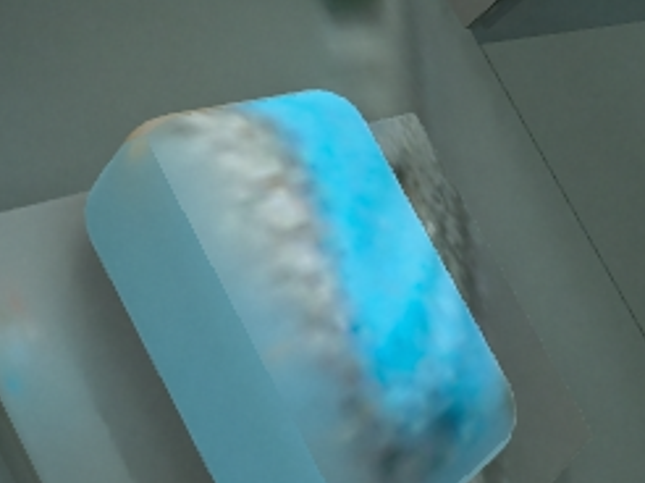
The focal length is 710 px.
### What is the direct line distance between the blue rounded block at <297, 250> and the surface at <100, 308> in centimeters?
4.5

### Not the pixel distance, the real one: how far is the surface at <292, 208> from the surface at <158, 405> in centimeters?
4.9

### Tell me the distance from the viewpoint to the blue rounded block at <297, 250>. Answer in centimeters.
12.8

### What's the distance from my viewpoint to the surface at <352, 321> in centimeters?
12.8

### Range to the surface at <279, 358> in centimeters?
11.8

